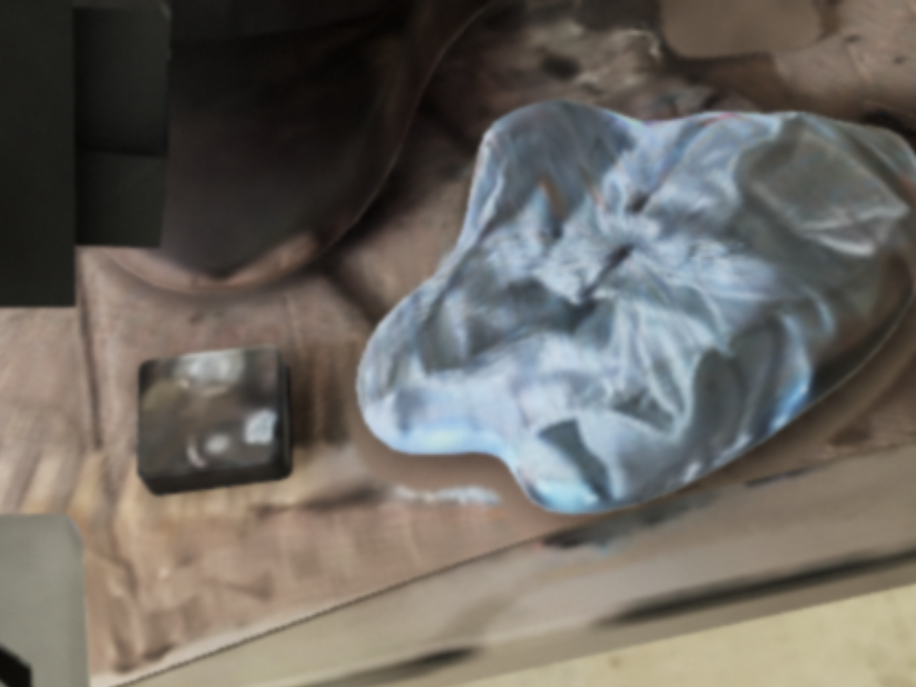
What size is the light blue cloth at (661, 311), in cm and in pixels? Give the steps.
Real span ≈ 16.4 cm
Edges: (406, 297), (898, 324)
Span in pixels = √((898 − 406)² + (324 − 297)²) = 493 px
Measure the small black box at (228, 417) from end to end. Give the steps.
Real span ≈ 4.9 cm
Edges: (136, 429), (289, 410)
Span in pixels = √((289 − 136)² + (429 − 410)²) = 154 px
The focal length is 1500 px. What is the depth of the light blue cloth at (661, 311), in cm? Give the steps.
Depth = focal length × real span / span in pixels = 1500 × 16.4 / 493 = 49.9 cm
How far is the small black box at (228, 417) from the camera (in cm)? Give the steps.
Depth = focal length × real span / span in pixels = 1500 × 4.9 / 154 = 47.7 cm
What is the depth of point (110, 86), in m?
0.263
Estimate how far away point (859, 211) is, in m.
0.503
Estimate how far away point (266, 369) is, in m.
0.503
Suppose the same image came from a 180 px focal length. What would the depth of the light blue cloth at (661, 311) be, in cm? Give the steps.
Depth = focal length × real span / span in pixels = 180 × 16.4 / 493 = 6.0 cm
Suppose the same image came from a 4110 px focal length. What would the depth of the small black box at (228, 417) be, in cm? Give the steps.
Depth = focal length × real span / span in pixels = 4110 × 4.9 / 154 = 130.8 cm
